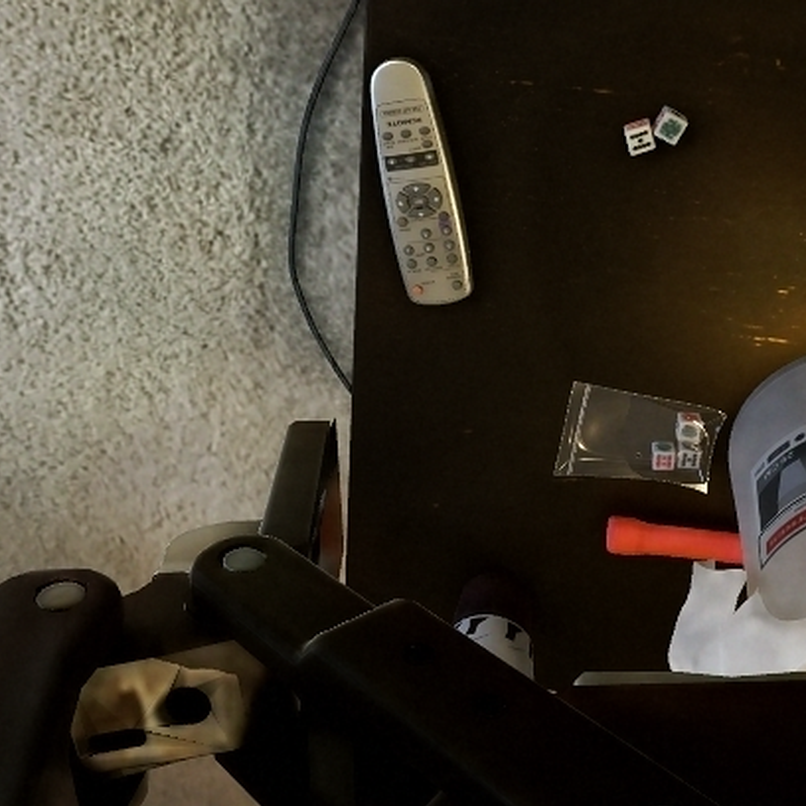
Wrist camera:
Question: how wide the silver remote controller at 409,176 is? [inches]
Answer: 1.9 inches

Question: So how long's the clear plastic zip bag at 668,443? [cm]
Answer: 11.1 centimeters

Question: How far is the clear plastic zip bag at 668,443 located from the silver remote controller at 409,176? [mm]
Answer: 272 millimeters

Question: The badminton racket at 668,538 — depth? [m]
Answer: 0.811 meters

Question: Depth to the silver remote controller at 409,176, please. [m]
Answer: 0.678 meters

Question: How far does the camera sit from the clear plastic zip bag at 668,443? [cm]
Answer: 77.6 centimeters

